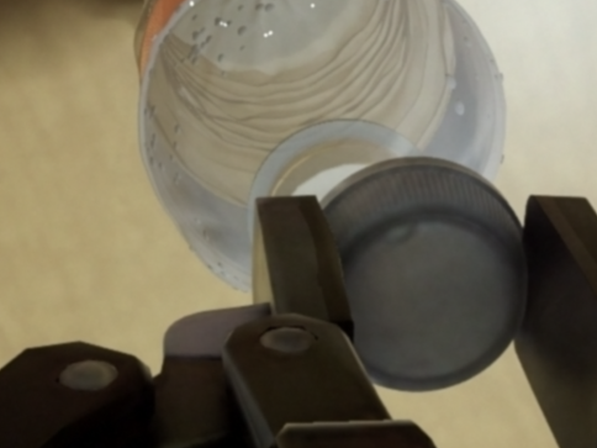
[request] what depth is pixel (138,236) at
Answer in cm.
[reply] 41.6
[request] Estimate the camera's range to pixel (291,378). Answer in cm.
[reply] 12.0
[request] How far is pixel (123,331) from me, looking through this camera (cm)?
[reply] 42.8
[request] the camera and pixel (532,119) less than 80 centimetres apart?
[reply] Yes
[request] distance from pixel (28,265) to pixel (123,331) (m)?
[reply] 0.036
